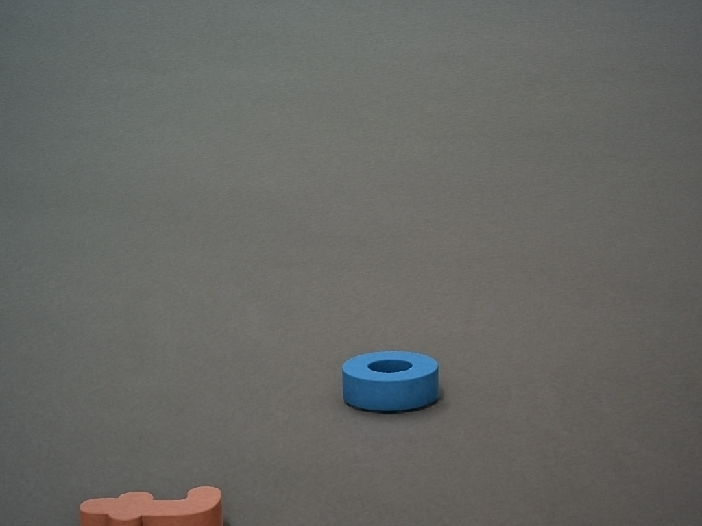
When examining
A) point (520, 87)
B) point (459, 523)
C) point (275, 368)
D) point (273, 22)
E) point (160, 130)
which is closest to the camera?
point (459, 523)

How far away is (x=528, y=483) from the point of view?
53.0cm

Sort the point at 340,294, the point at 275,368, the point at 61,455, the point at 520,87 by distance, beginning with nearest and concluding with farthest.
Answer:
the point at 61,455 → the point at 275,368 → the point at 340,294 → the point at 520,87

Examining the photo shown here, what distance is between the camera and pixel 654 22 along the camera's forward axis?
115.2 cm

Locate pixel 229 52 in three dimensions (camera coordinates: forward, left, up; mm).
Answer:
(1104, 58, 101)

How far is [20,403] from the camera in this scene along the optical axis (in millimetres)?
596

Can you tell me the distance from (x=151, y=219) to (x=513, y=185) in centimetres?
13.1

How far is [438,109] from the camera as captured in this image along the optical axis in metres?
0.956

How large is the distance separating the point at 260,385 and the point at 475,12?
24.51 inches

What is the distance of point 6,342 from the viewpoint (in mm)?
650

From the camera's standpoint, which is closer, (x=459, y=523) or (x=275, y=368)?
(x=459, y=523)

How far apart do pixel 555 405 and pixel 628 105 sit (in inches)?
15.23

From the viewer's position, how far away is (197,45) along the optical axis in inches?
44.30

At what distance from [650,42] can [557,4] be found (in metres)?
0.131

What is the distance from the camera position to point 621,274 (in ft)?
2.300

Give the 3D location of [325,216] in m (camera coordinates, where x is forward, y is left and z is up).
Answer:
(0.782, 0.009, 0.016)

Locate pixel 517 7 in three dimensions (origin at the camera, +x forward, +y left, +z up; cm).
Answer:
(121.2, -8.8, 13.5)

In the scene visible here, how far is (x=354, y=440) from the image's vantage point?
0.562 m

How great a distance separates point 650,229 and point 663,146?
127mm

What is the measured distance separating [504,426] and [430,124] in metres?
0.369

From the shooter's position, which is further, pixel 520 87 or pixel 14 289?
pixel 520 87

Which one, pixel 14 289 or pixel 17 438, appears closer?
pixel 17 438

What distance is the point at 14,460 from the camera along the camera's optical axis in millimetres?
555
